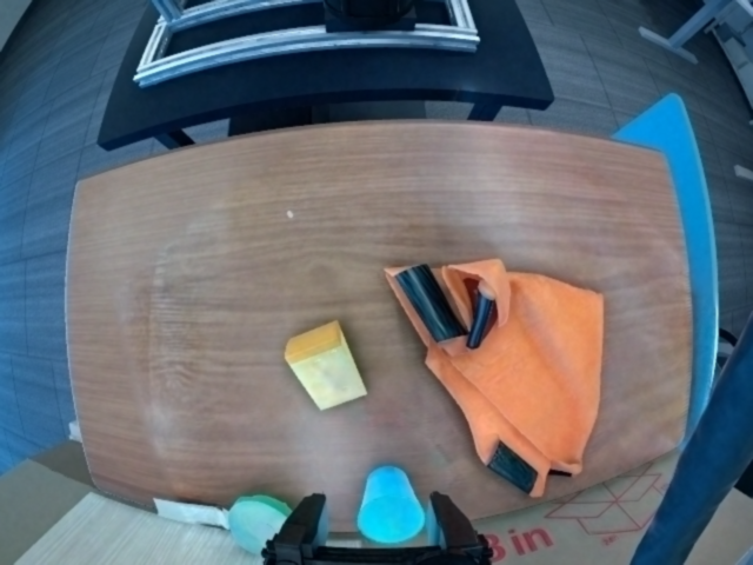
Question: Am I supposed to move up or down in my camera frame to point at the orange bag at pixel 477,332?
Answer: up

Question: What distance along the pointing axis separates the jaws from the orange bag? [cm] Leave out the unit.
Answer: 4.5

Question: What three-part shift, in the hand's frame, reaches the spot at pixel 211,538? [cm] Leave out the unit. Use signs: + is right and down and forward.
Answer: [-14.5, +9.4, +6.1]

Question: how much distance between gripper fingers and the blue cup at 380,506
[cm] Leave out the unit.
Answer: 7.6

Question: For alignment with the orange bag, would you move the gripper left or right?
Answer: right

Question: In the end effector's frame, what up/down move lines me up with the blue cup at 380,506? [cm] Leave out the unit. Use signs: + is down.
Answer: +4.0

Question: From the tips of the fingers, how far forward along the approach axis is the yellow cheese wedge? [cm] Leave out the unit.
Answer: 6.1

